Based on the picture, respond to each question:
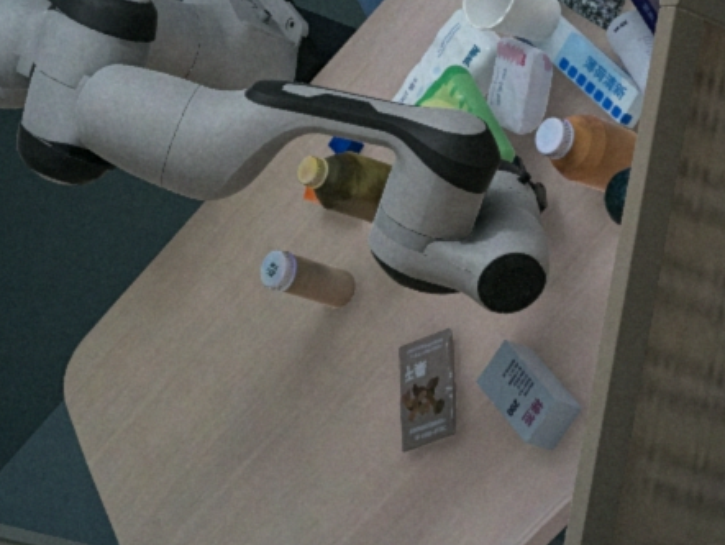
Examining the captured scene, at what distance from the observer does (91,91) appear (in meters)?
3.699

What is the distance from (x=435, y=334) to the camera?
4004mm

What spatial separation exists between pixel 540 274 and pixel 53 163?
1.709ft

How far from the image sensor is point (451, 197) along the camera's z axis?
3.643 metres

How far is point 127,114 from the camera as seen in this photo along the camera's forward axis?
144.96 inches

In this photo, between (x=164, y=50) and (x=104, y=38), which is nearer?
(x=104, y=38)

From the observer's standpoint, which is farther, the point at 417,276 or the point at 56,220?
the point at 56,220

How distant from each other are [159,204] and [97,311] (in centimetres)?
19.9

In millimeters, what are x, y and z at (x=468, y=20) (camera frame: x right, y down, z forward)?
(113, -268, 3932)

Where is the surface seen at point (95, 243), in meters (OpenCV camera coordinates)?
(-0.416, -0.045, 5.774)

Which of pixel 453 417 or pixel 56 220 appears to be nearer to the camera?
pixel 453 417

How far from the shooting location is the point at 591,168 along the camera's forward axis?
3810 millimetres

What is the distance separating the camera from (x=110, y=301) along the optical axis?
18.746 ft

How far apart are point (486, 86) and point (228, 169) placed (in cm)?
45.9

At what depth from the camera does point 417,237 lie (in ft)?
12.008

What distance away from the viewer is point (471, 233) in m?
3.693

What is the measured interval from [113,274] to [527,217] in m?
2.091
